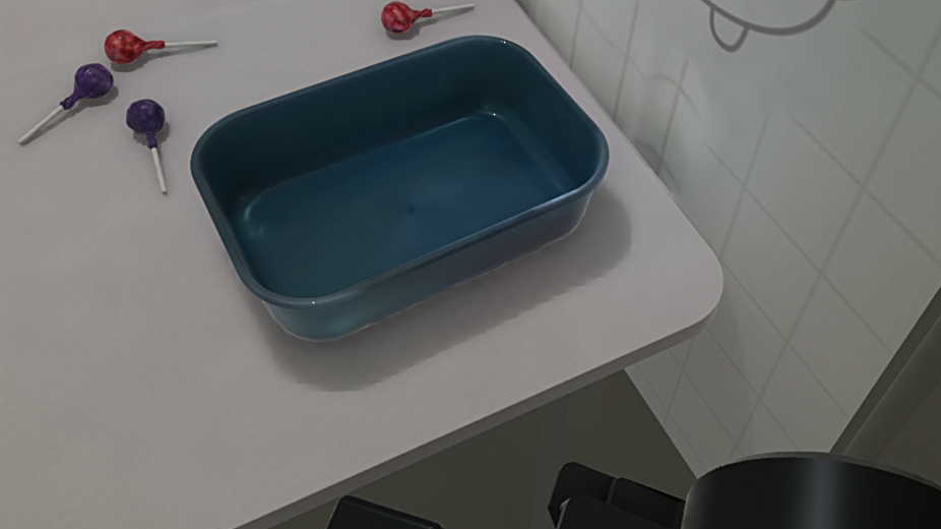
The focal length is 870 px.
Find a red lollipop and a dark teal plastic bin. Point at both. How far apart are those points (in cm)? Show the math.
Red lollipop: at (404, 20), depth: about 71.2 cm
Dark teal plastic bin: at (378, 241), depth: about 58.0 cm
Offset in the image plane: about 17.4 cm
Depth offset = 71.2 - 58.0 = 13.2 cm
Straight-line distance = sqrt(offset in the image plane^2 + depth offset^2) = sqrt(17.4^2 + 13.2^2) = 21.8 cm
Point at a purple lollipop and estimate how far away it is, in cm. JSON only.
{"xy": [103, 82], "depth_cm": 65.2}
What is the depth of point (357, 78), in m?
0.60
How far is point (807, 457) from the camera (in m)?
0.17
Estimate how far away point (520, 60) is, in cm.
62.5
